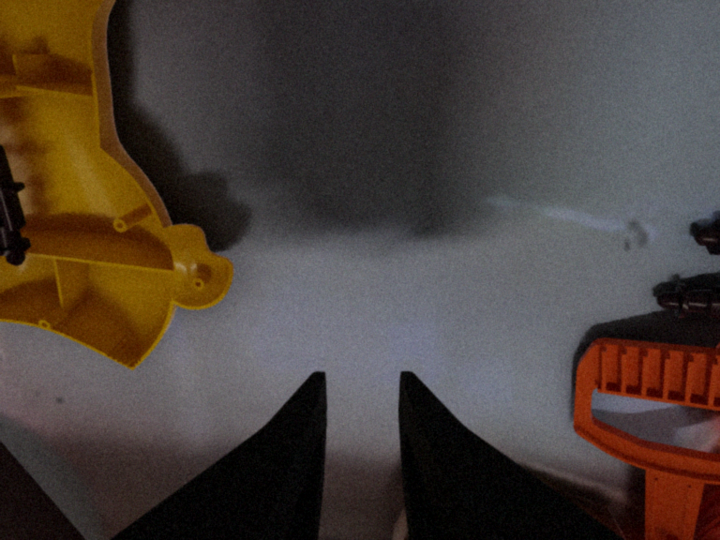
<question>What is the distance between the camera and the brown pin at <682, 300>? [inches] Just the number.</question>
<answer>5.8</answer>
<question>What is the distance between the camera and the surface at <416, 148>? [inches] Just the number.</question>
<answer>5.8</answer>
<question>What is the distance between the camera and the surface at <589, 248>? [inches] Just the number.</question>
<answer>6.1</answer>
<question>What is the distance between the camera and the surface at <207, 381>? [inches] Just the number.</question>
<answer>8.0</answer>
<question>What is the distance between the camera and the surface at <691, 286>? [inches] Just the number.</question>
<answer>6.1</answer>
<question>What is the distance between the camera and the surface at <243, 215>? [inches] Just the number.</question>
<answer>6.5</answer>
